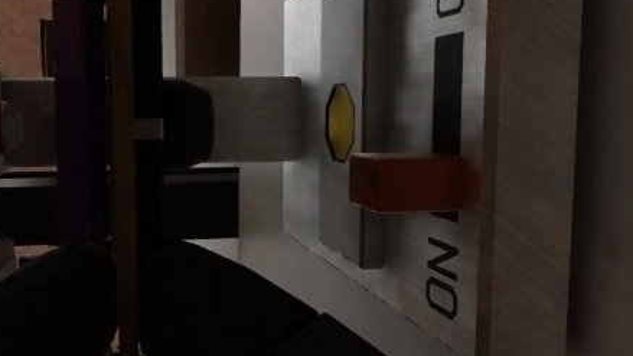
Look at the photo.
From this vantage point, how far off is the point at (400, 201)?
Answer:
I'd say 139 mm.
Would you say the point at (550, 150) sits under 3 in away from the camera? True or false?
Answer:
False.
